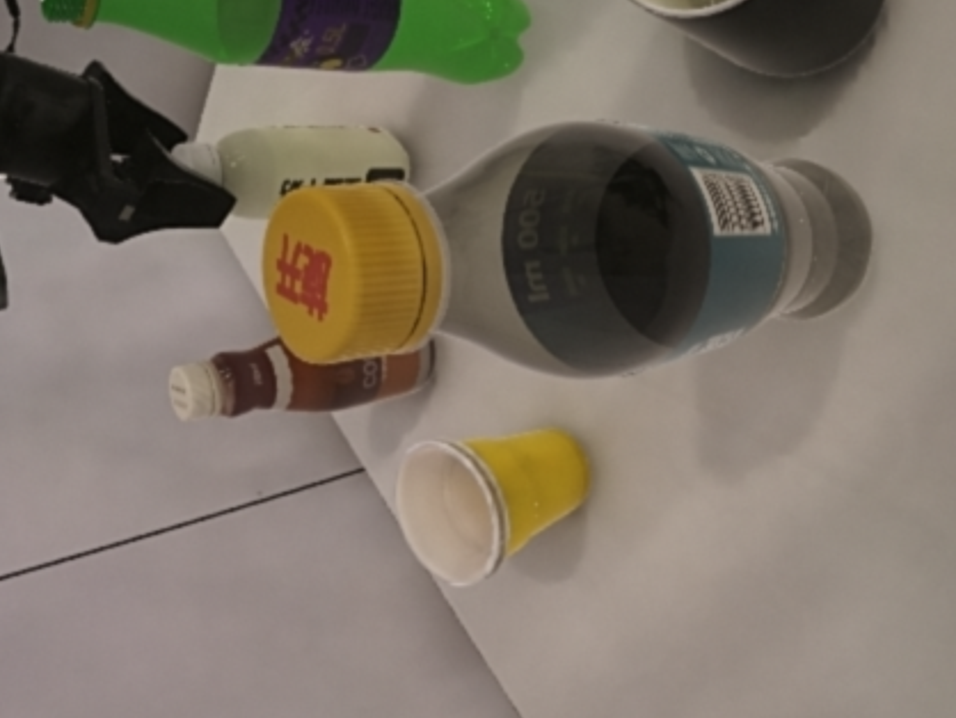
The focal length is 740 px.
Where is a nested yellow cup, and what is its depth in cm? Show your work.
Pixel: (469, 520)
Endpoints: (415, 446), (482, 579)
Apparent span = √((482 - 415)² + (579 - 446)²) = 149 px
Physical span ≈ 7.3 cm
Distance = focal length × physical span / apparent span = 740 × 7.3 / 149 = 36.3 cm
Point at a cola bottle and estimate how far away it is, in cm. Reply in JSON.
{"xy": [614, 202], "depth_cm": 13.4}
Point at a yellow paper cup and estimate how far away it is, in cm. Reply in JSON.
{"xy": [554, 472], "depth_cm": 36.8}
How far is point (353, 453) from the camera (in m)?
0.568
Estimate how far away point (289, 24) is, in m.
0.267
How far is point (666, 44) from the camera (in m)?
0.296
